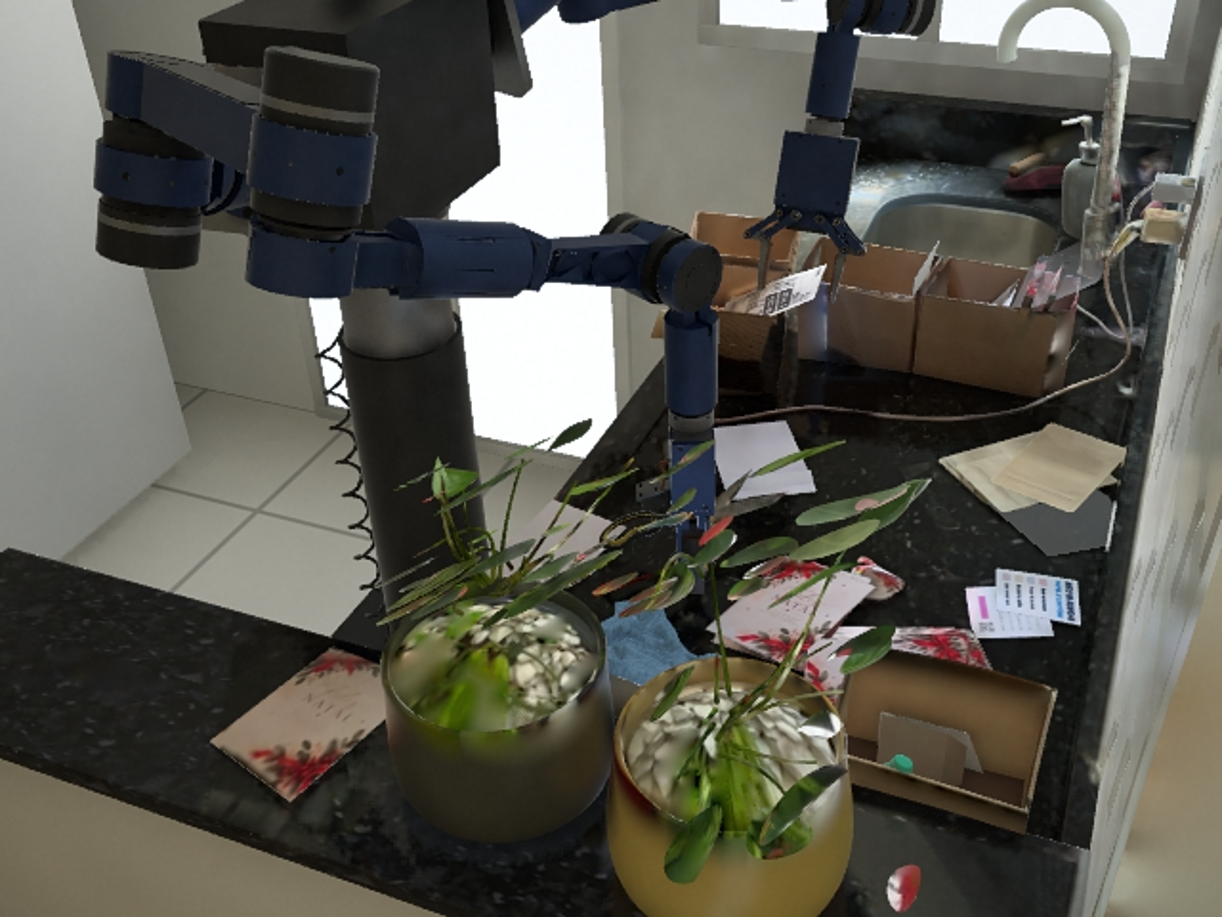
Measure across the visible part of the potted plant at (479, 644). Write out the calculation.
Actual size ≈ 16.9 cm
Opposite edges: (388, 638), (607, 654)
Size in pixels = sqrt((607 - 388)^2 + (654 - 638)^2) = 220 px
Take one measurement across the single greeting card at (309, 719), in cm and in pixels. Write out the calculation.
Actual size ≈ 14.6 cm
Opposite edges: (250, 771), (375, 662)
Size in pixels = sqrt((375 - 250)^2 + (771 - 662)^2) = 166 px
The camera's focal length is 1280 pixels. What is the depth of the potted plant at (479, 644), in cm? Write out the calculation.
Distance = focal length * actual size / size in pixels = 1280 * 16.9 / 220 = 98.3 cm
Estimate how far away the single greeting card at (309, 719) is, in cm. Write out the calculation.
Distance = focal length * actual size / size in pixels = 1280 * 14.6 / 166 = 112.6 cm
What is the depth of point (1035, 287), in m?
1.571
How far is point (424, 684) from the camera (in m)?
0.945
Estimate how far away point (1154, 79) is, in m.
2.097
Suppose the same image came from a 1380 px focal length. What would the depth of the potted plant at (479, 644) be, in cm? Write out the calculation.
Distance = focal length * actual size / size in pixels = 1380 * 16.9 / 220 = 106.0 cm
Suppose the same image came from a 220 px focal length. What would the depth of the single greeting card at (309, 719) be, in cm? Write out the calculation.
Distance = focal length * actual size / size in pixels = 220 * 14.6 / 166 = 19.3 cm
